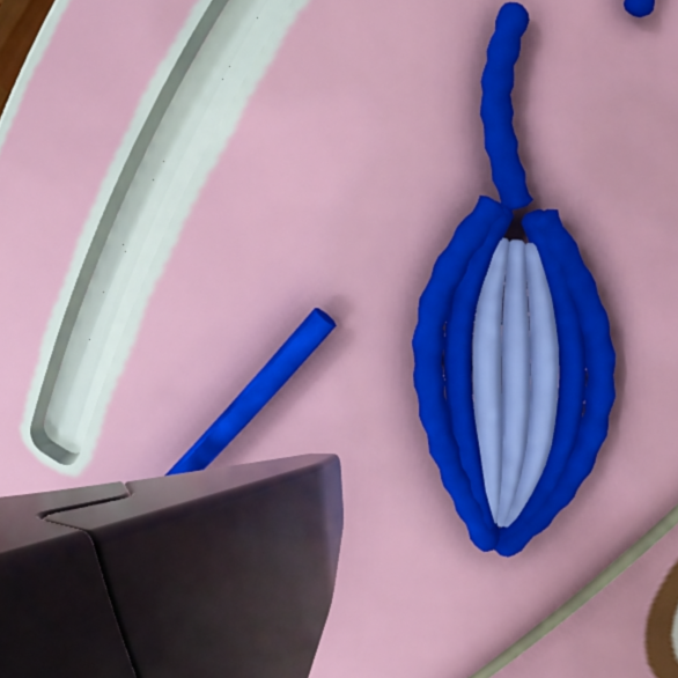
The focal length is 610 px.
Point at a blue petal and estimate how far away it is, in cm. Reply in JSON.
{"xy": [508, 487], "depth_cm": 12.3}
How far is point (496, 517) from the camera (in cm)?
12.6
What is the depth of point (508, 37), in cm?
9.3
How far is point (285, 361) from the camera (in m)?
0.113
